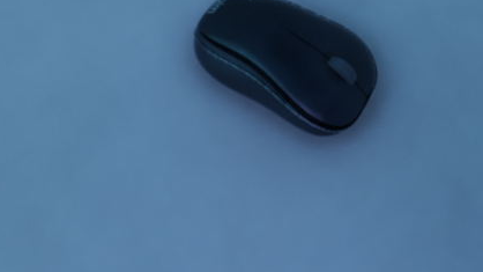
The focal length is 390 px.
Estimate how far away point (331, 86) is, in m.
0.180
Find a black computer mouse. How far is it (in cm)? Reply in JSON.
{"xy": [237, 41], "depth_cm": 18.6}
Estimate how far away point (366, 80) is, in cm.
19.1
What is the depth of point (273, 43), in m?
0.182
